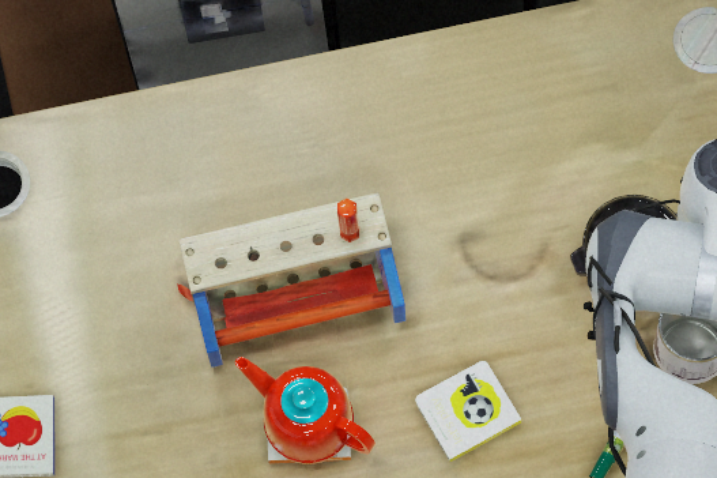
The real-world width of the white book near (463, 422) is close to 0.10 metres.
The physical width of the teal teapot lid near (305, 392) comes out to 0.06 metres.
The range from the camera to the red toy screwdriver handle near (347, 226) is 2.85 metres.
